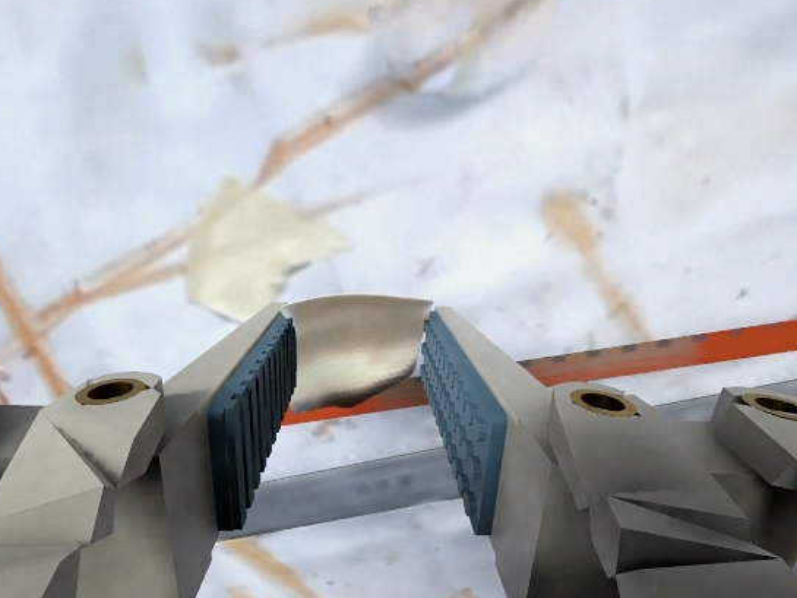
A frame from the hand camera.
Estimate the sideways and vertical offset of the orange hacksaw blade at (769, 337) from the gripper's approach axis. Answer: Right: 15.2 cm; down: 1.2 cm
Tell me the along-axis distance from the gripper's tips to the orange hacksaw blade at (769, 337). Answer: 4.4 cm
